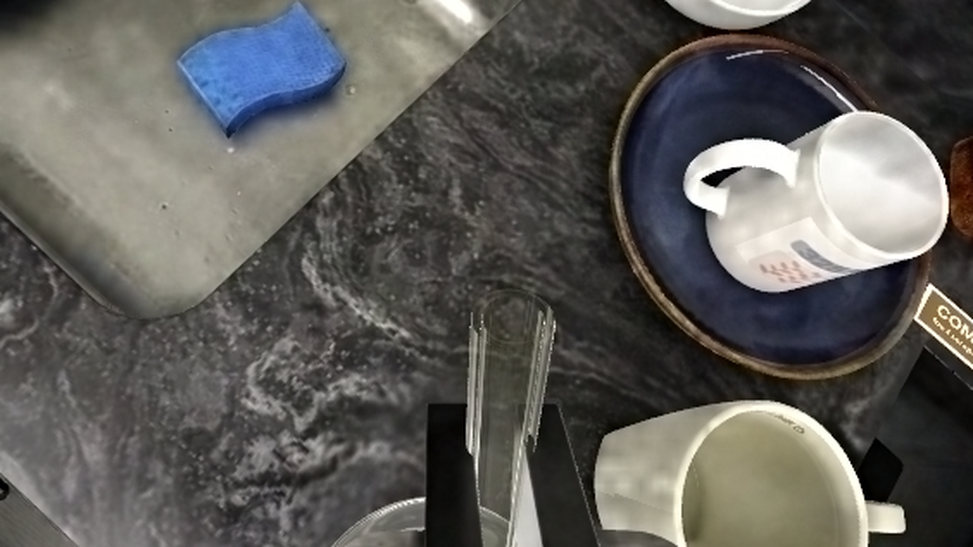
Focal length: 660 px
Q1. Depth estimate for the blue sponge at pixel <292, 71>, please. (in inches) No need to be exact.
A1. 21 inches

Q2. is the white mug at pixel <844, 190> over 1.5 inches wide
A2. Yes

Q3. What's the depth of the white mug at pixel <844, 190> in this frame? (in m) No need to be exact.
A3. 0.40 meters

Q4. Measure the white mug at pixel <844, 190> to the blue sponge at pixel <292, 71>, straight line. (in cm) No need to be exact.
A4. 40 centimeters

